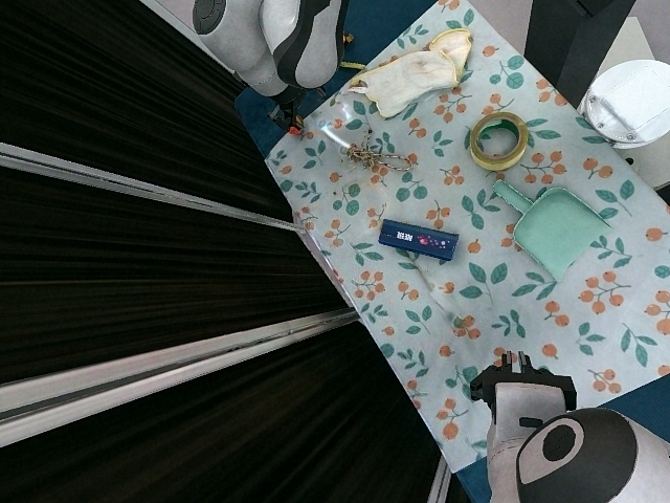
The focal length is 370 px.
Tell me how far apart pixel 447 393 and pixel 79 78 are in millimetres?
1058

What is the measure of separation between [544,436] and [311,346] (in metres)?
0.821

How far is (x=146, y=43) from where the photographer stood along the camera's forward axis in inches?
40.26

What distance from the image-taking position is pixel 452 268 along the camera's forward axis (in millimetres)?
779

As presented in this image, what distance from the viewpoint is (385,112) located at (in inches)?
33.14

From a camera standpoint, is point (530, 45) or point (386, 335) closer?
point (386, 335)

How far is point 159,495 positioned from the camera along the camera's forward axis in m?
0.473

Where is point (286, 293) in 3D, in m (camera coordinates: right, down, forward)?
(-0.158, 0.137, 1.185)

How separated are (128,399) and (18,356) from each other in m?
0.156

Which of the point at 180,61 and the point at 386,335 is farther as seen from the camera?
the point at 180,61

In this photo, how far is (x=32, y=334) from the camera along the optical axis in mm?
509

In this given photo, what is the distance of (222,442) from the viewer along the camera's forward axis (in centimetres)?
60.0

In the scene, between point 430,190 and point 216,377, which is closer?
point 216,377

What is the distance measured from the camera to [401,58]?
2.720 ft

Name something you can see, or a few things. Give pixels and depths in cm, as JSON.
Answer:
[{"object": "yellow tape roll", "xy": [493, 162], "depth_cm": 71.4}, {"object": "white cloth", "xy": [443, 59], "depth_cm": 78.2}, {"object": "light green dustpan", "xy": [560, 218], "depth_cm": 70.5}]

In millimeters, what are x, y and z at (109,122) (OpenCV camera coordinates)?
(-532, -305, 863)

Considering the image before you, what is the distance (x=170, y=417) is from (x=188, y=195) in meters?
0.654

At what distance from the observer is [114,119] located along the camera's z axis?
2.878ft
